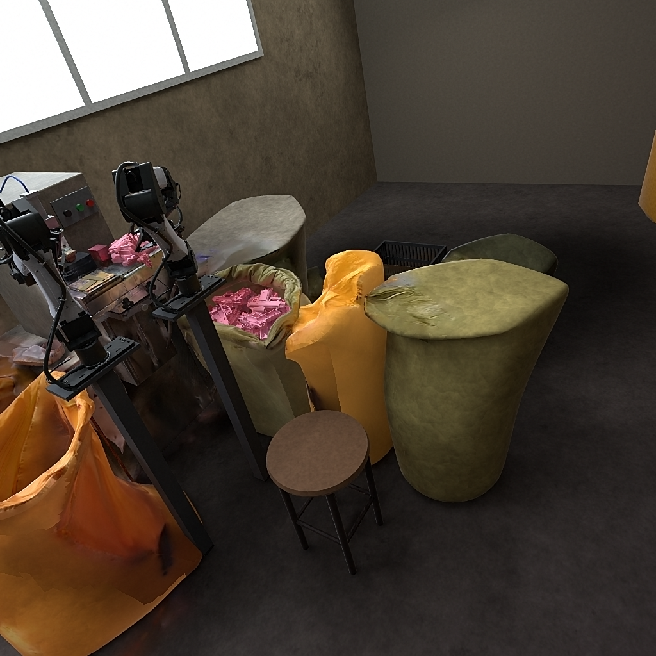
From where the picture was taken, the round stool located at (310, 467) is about 4.4 ft away.
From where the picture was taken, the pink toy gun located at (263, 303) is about 5.9 ft away.
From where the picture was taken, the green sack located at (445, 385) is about 4.8 ft away.
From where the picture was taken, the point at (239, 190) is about 10.1 ft away.
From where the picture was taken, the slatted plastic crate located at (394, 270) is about 8.1 ft away.
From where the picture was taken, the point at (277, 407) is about 6.1 ft away.
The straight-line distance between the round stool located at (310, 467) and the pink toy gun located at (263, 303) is 2.3 ft.
